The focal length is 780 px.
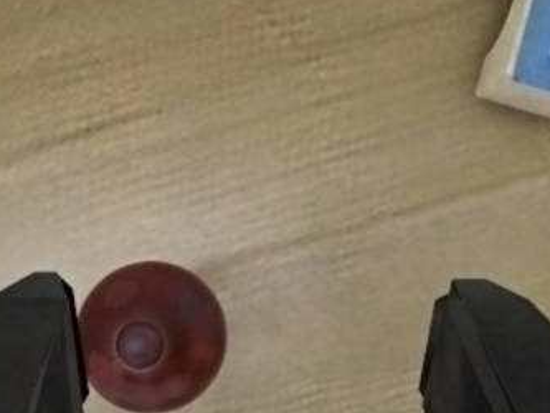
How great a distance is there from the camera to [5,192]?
0.26m

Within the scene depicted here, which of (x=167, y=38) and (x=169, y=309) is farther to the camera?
(x=167, y=38)

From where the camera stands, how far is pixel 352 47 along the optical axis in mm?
278

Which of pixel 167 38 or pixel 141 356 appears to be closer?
pixel 141 356

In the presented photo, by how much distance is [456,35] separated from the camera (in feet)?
0.93

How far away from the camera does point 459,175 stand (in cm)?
27.7

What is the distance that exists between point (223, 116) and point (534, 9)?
0.341 feet

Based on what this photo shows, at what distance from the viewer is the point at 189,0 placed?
27.5cm

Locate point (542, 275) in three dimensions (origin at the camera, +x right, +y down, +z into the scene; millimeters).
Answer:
(93, 24, 276)

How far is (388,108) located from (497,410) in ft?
0.66

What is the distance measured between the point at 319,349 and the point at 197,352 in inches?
4.78

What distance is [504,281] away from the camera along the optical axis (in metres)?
0.28

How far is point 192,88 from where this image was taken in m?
0.27

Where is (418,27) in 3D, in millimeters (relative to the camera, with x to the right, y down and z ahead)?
(50, -63, 281)

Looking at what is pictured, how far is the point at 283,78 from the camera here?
275 mm

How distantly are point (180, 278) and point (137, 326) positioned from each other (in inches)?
0.94
